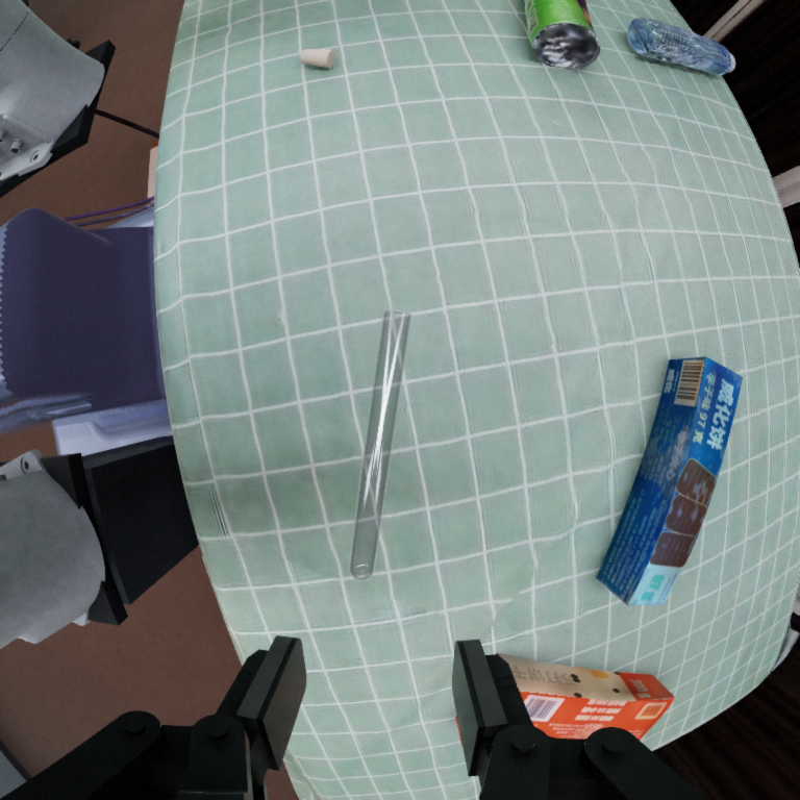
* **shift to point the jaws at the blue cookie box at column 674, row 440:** right 22 centimeters; up 4 centimeters
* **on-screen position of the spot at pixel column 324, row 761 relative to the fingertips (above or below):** below
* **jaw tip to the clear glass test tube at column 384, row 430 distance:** 17 centimeters
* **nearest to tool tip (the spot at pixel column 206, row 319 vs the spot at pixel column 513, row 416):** the spot at pixel column 513, row 416
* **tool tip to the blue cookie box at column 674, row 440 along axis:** 16 centimeters
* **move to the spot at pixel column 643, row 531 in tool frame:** right 20 centimeters; down 3 centimeters; forward 16 centimeters
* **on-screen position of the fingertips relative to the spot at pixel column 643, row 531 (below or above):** below
